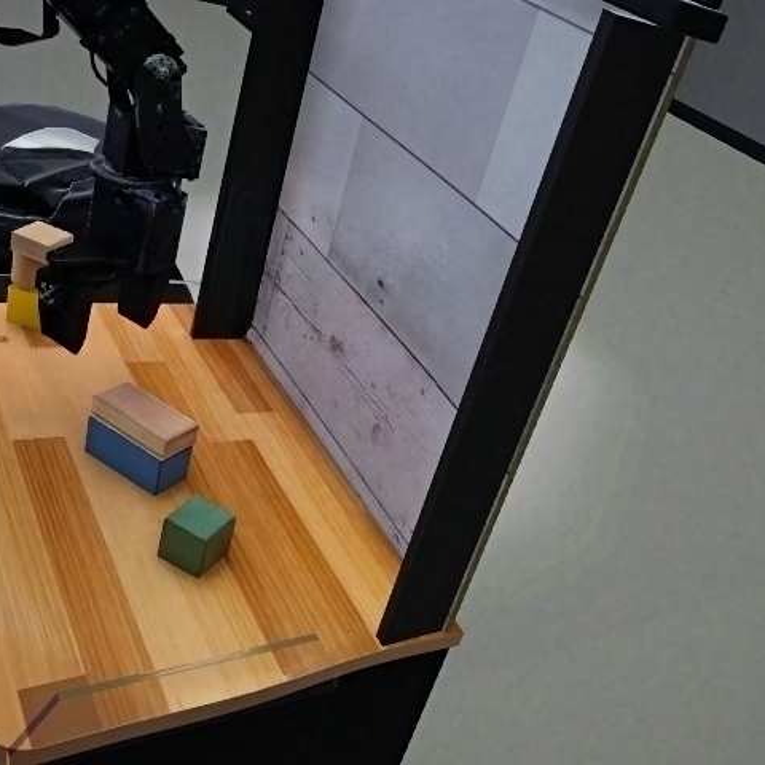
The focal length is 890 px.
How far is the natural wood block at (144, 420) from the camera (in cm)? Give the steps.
True size: about 6.3 cm
Opposite edges: (100, 393), (187, 447)
Size in the image = sqrt((187 - 100)^2 + (447 - 393)^2) = 102 px
Depth = focal length * true size / size in the image = 890 * 6.3 / 102 = 55.0 cm
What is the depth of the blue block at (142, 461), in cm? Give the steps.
True size: about 6.6 cm
Opposite edges: (84, 445), (187, 474)
Size in the image = sqrt((187 - 84)^2 + (474 - 445)^2) = 107 px
Depth = focal length * true size / size in the image = 890 * 6.6 / 107 = 54.9 cm
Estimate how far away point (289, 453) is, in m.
0.635
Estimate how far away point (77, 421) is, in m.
0.592
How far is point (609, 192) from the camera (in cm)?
39.8
